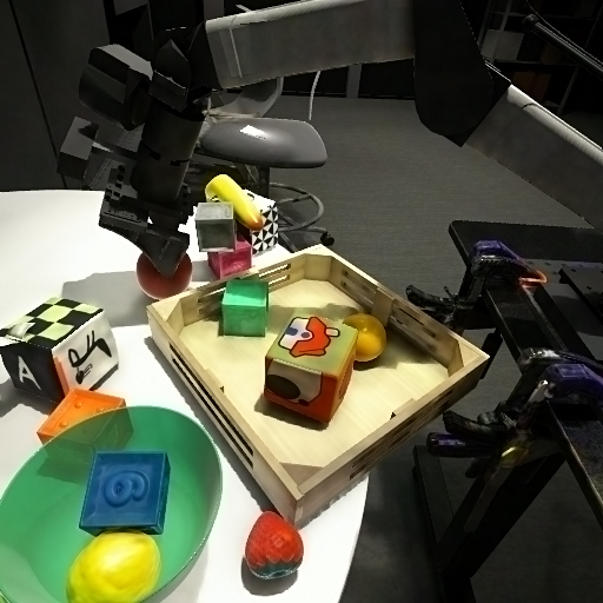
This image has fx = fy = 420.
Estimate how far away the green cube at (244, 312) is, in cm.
55.5
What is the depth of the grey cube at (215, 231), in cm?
63.4
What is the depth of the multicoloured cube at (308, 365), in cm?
45.1
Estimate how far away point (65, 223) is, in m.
0.768
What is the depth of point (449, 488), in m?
1.193
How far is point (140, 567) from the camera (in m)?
0.295
